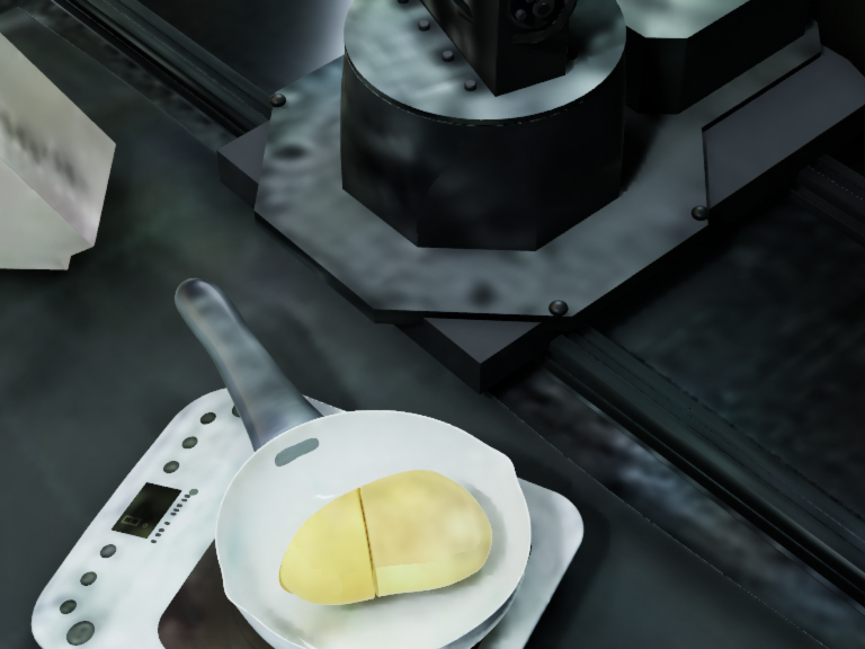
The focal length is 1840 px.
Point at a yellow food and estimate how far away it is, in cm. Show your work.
Location: (380, 527)
Endpoints: (285, 553), (487, 518)
Apparent size = √((487 - 285)² + (553 - 518)²) = 205 px
Actual size ≈ 7.7 cm
Depth = focal length · actual size / apparent size = 1840 · 7.7 / 205 = 69.1 cm
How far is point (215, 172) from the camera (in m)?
0.916
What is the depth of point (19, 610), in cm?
74.0
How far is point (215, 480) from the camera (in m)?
0.740
